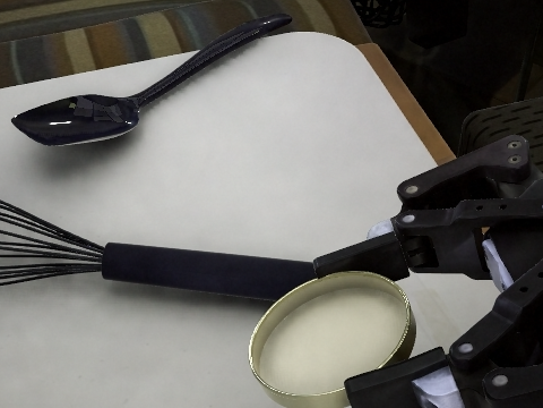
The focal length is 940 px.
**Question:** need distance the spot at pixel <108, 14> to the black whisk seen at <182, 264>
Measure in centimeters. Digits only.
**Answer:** 72.3

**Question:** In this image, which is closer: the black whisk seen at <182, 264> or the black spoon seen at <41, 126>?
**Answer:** black whisk

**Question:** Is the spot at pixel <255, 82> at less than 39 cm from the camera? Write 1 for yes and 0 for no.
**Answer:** 0

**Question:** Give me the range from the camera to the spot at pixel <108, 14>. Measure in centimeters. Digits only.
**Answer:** 115.9

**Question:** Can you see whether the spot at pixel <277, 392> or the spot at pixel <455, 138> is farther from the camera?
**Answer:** spot at pixel <455, 138>

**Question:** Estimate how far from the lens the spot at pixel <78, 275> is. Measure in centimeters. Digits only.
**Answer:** 53.2

